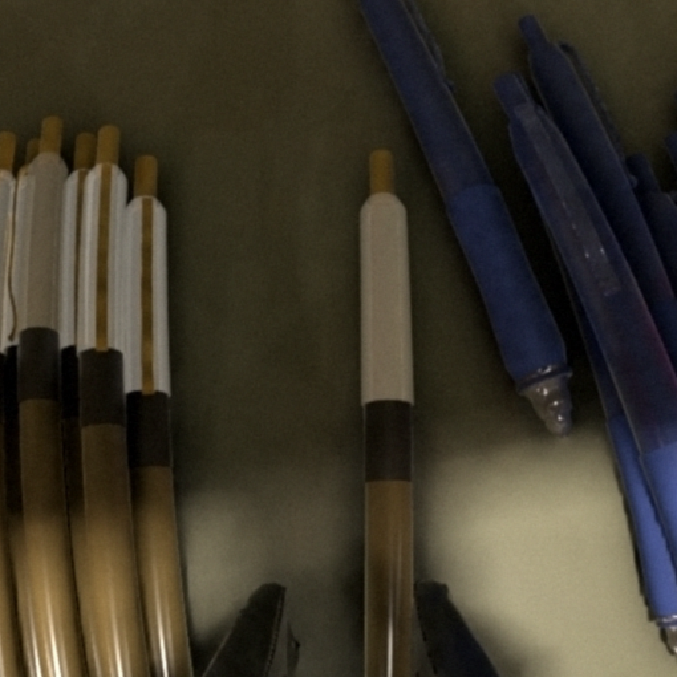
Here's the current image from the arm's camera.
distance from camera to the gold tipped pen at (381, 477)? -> About 11.0 cm from the camera.
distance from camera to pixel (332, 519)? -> About 11.7 cm from the camera.
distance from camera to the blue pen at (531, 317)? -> About 11.7 cm from the camera.
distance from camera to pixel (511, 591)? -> About 11.1 cm from the camera.
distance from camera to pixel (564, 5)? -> About 16.0 cm from the camera.
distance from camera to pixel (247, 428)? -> About 12.4 cm from the camera.
